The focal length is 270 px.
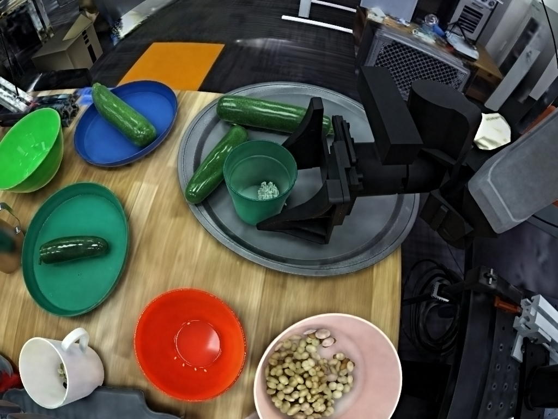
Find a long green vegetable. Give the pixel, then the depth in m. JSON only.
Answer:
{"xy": [281, 117], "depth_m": 0.367}

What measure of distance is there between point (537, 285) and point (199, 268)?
512mm

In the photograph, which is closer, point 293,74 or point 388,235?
point 388,235

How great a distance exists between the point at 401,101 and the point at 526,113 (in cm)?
53.5

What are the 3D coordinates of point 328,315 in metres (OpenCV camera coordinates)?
(0.041, 0.086, 0.208)

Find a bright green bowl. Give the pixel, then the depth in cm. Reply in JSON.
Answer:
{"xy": [20, 151], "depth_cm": 31.9}

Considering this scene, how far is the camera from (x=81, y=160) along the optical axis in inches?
13.89

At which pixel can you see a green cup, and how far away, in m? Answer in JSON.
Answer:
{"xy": [248, 163], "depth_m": 0.310}

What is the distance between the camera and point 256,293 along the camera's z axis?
0.299 metres

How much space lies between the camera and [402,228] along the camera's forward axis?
0.341 m

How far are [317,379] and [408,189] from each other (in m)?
0.219

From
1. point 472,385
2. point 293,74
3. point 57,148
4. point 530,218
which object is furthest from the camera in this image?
point 293,74

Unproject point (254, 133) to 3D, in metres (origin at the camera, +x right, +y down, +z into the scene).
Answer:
(-0.036, -0.114, 0.395)

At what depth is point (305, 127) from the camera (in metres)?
0.271

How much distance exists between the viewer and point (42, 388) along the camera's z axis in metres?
0.164

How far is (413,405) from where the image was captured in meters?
0.819

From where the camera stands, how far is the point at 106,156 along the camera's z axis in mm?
357

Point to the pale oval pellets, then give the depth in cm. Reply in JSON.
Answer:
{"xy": [281, 376], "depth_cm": 24.2}

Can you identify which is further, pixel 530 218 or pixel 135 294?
pixel 530 218

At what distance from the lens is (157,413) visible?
201 mm

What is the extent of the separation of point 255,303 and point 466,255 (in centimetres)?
29.3

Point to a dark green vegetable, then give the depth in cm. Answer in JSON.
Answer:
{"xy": [74, 247], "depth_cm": 26.6}

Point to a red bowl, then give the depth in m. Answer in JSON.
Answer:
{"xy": [197, 341], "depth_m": 0.265}
